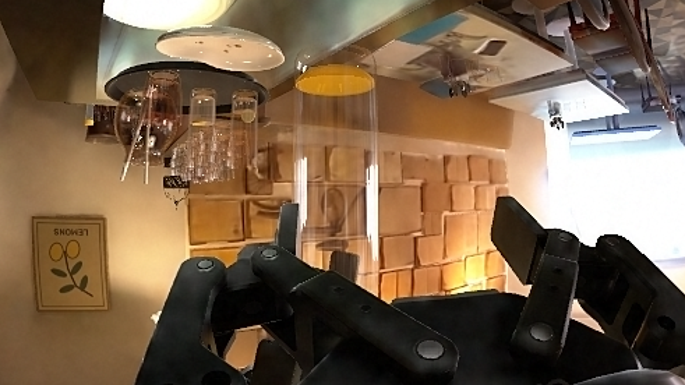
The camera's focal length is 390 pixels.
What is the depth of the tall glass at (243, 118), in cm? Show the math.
Real size ≈ 16.9 cm
Edges: (242, 168), (245, 89)
Size in pixels = √((245 − 242)² + (168 − 89)²) = 79 px
Distance from the camera = focal length × real size / size in pixels = 390 × 16.9 / 79 = 83.4 cm
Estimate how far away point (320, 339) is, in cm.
9.3
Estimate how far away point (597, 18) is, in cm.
83.1
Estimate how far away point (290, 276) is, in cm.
10.0
